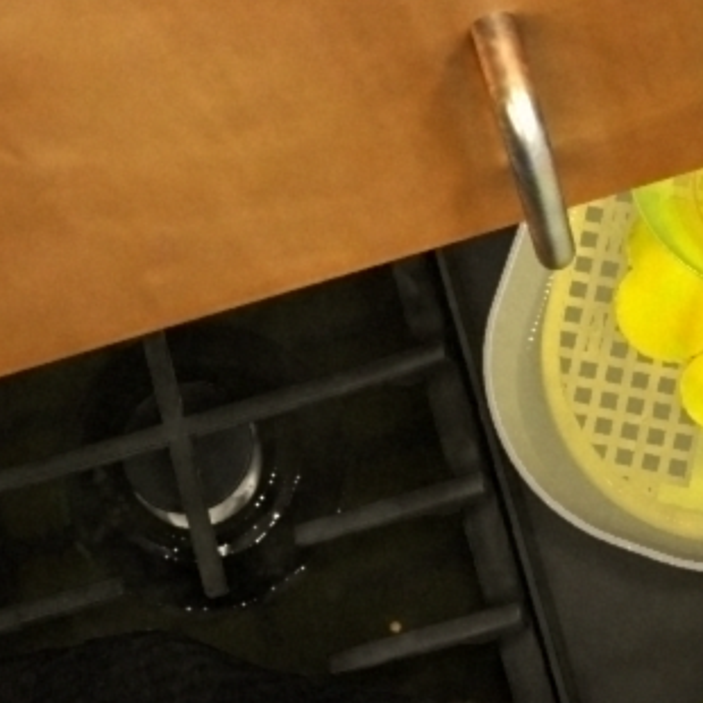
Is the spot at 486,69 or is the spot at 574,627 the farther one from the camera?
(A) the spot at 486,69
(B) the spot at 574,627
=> B
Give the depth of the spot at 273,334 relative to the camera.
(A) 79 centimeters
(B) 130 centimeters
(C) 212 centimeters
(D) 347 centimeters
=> B
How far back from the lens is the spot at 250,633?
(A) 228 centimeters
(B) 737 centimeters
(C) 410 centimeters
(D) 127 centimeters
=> D
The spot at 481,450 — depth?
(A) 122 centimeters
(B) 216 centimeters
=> A
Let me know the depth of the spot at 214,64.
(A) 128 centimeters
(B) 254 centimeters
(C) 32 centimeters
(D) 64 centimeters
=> D
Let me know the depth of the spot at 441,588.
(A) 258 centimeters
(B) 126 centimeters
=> B
